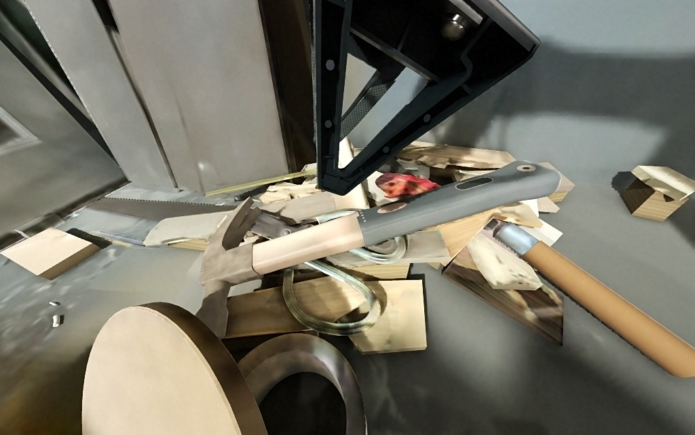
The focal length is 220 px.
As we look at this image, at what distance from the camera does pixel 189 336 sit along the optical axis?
0.098m

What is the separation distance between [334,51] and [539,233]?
1.099ft

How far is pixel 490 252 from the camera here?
0.253m

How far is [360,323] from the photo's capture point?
0.186 metres

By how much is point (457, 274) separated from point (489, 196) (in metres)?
0.094

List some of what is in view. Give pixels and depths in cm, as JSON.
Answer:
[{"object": "hammer", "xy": [314, 245], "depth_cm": 20.3}, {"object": "wood offcut", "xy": [548, 302], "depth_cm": 22.5}]

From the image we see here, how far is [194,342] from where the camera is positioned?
0.317 ft

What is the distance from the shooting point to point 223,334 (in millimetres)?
183

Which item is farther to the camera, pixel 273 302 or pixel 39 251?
pixel 39 251

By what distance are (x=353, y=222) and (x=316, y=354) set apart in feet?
0.366

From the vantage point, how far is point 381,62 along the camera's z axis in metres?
0.132

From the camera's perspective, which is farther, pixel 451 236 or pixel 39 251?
pixel 39 251

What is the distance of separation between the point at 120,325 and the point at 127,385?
3.1 centimetres

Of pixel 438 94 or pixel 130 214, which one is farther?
pixel 130 214

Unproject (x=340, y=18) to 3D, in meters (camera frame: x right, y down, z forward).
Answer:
(-0.002, -0.059, 0.064)

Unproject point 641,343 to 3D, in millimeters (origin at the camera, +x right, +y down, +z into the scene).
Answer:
(257, 110, 190)

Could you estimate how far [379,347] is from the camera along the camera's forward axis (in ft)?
0.631

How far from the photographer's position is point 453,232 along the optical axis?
0.261 metres
